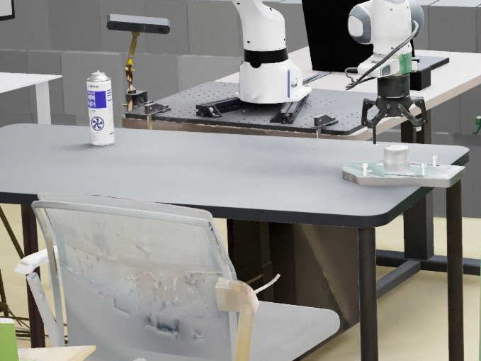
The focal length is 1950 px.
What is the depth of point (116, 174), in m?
4.623
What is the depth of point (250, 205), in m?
4.299
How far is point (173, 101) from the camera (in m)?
5.332
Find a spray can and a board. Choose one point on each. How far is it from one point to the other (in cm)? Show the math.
Spray can: pixel (99, 86), depth ~ 488.0 cm
Board: pixel (354, 174), depth ~ 446.2 cm
Difference across the image ~ 67.4 cm
Depth difference = 488.0 - 446.2 = 41.8 cm
Straight-line distance = sqrt(difference across the image**2 + depth difference**2) = sqrt(67.4**2 + 41.8**2) = 79.3 cm
